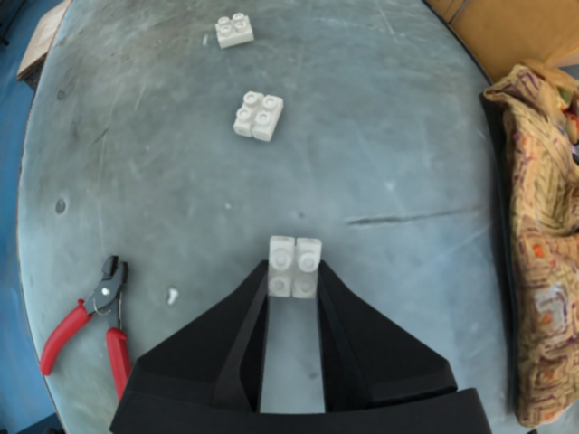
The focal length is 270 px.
[INFO] depth of the red handled pliers at (104, 292) (cm): 12
[INFO] depth of the white connector at (251, 120) (cm): 14
[INFO] depth of point (260, 89) (cm): 15
[INFO] depth of point (459, 199) (cm): 14
